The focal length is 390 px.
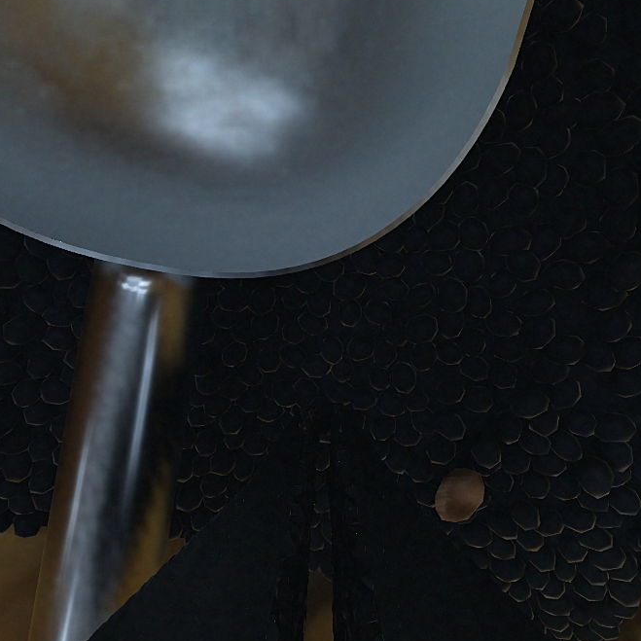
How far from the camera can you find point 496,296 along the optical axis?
10.2cm

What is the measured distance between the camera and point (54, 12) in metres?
0.08

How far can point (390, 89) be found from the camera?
0.08 meters

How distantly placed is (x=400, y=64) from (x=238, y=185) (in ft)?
0.14

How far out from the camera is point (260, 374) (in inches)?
4.77

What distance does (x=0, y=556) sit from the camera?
121mm

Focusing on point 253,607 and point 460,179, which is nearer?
point 253,607

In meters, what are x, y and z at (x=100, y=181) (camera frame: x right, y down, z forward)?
(-0.045, -0.029, 0.079)

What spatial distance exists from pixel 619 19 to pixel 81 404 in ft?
0.46

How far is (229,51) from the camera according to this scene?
0.09 metres

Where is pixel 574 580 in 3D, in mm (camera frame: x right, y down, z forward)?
(76, 78, 120)

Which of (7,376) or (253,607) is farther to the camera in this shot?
(7,376)

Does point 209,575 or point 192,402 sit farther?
point 192,402

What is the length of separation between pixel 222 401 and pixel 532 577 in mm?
108

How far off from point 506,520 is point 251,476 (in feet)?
0.26

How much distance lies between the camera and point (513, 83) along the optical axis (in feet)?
0.31

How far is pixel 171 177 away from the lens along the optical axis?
0.09 m
